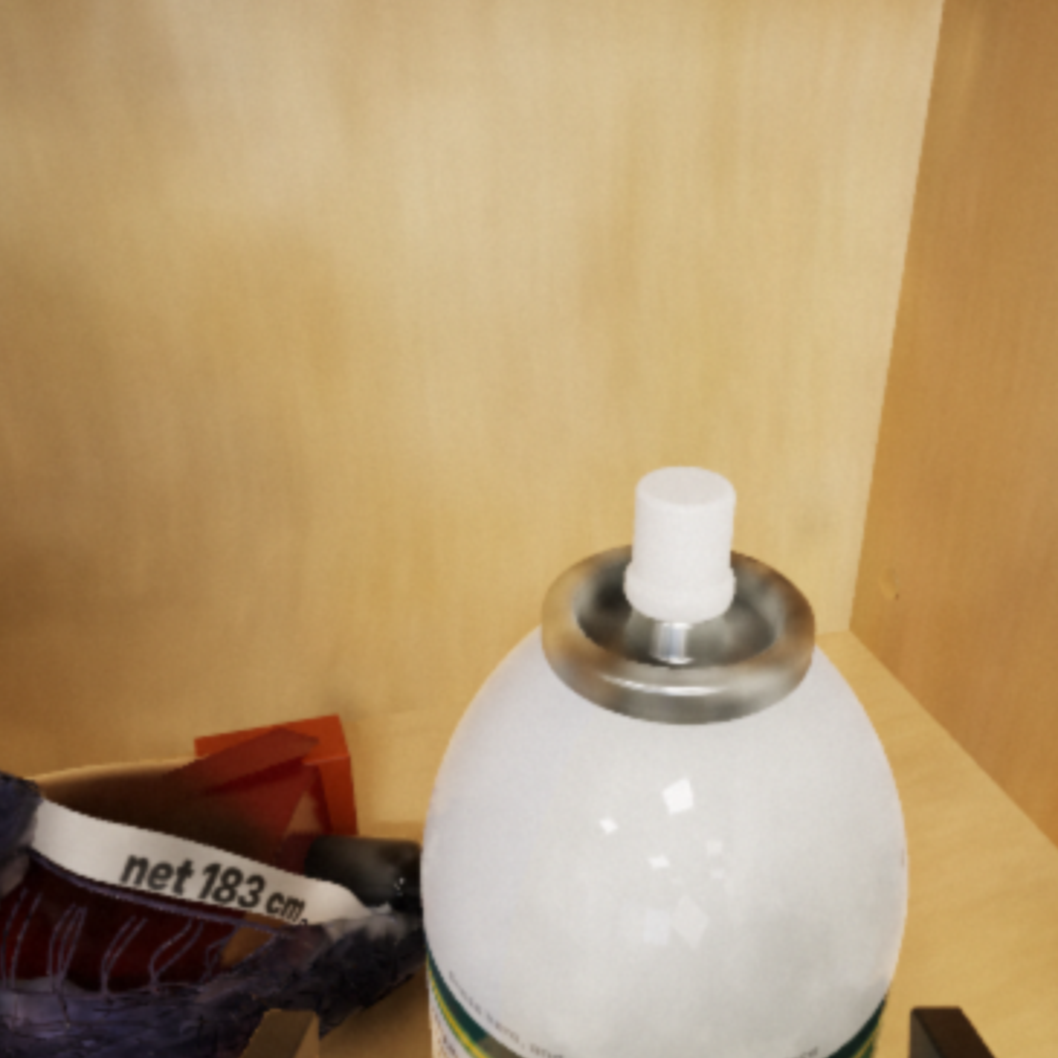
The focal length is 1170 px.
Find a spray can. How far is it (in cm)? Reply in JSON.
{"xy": [760, 879], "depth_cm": 12.6}
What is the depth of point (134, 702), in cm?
37.5
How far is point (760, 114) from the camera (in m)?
0.350
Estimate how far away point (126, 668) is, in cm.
36.9
